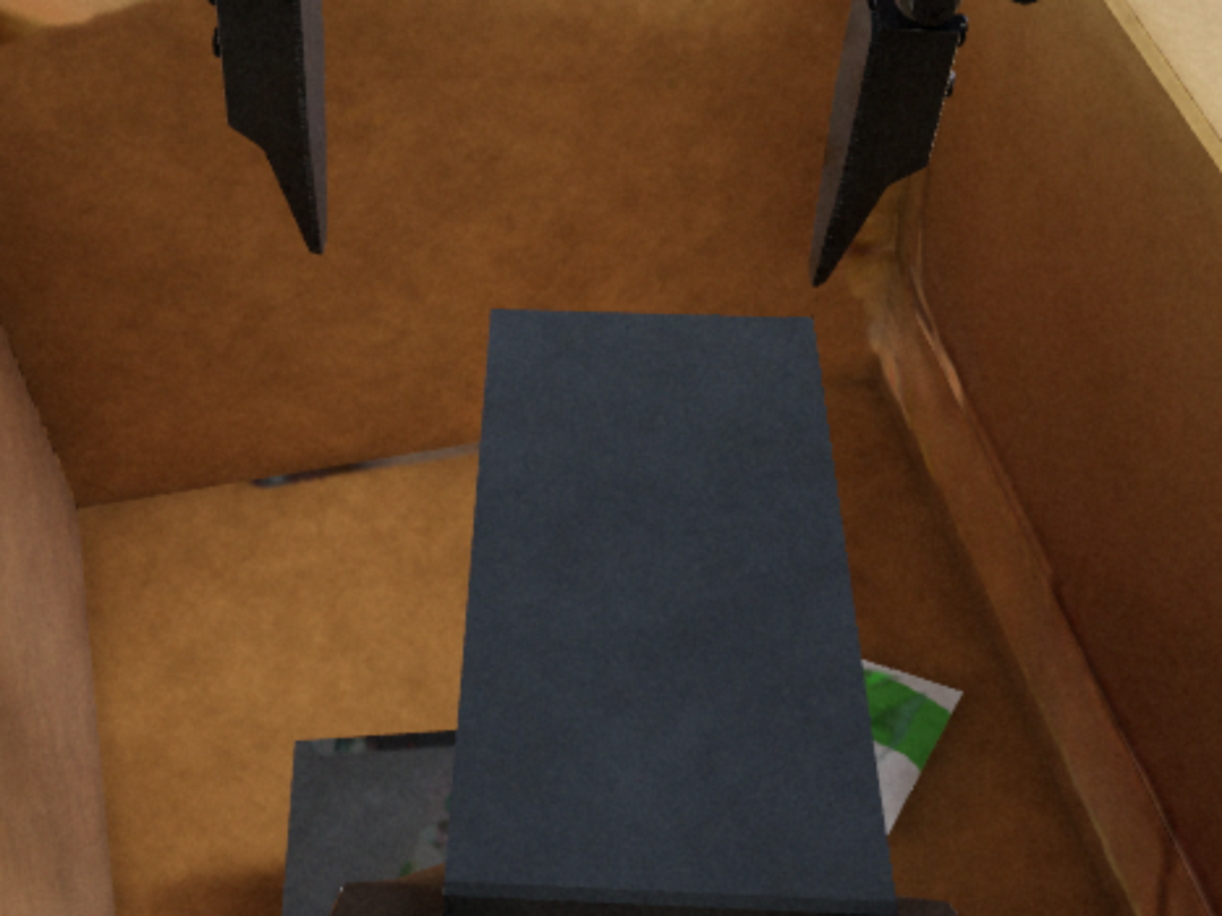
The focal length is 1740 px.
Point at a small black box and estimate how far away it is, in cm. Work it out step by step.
Position in the image: (728, 778)
Edge pixels: (458, 705), (868, 712)
Apparent size = √((868 − 458)² + (712 − 705)²) = 410 px
Physical size ≈ 4.6 cm
Distance = focal length × physical size ÷ apparent size = 1740 × 4.6 ÷ 410 = 19.5 cm
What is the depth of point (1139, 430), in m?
0.48
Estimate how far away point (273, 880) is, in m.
0.60
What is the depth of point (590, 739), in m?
0.19
